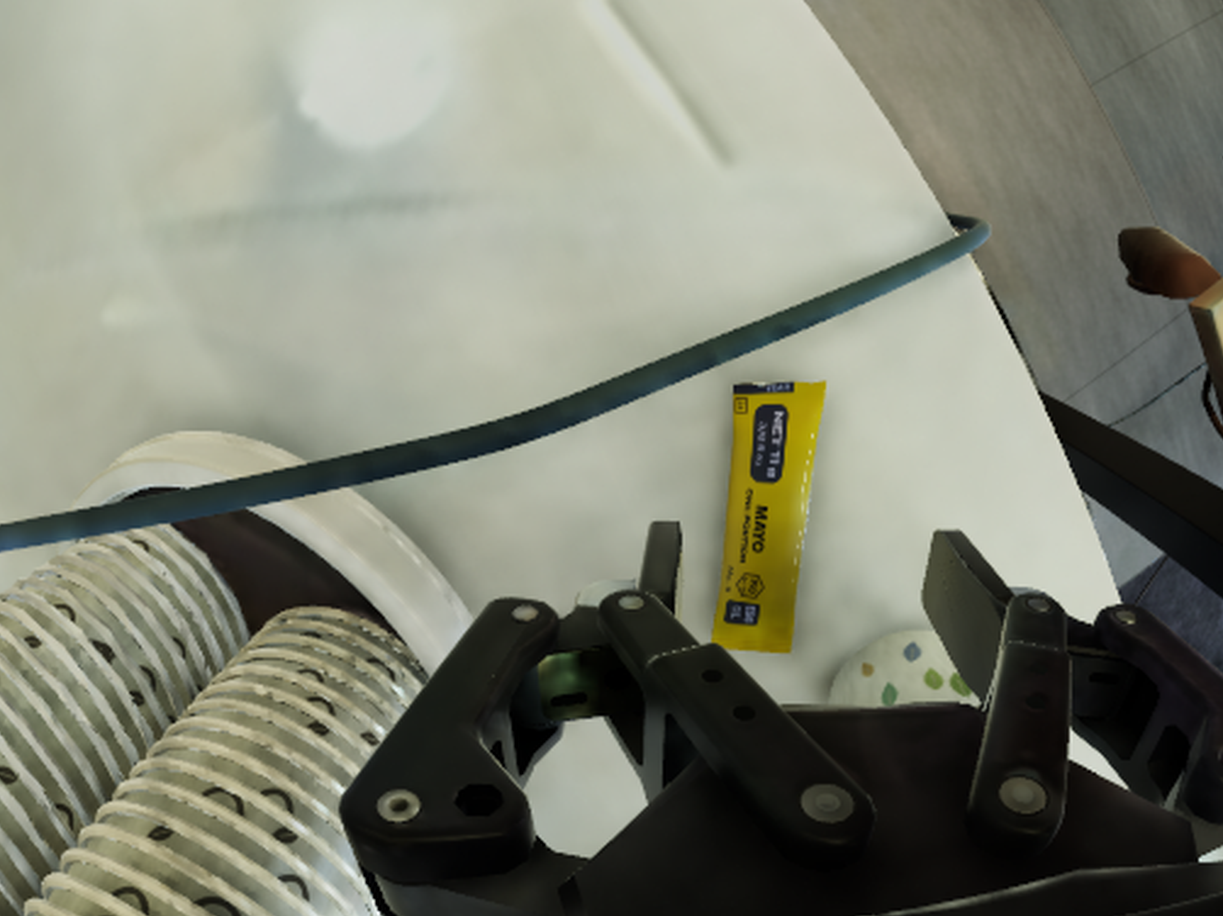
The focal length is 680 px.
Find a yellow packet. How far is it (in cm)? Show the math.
Pixel: (749, 610)
Endpoints: (726, 510), (805, 517)
Span in the image = sqrt((805 - 726)^2 + (517 - 510)^2) = 79 px
Physical span: about 2.6 cm
Depth = focal length * physical span / span in the image = 680 * 2.6 / 79 = 22.4 cm
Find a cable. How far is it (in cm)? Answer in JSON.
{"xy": [700, 354], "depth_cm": 14.1}
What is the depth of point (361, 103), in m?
0.19
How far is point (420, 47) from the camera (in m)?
0.18
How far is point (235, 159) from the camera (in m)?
0.19
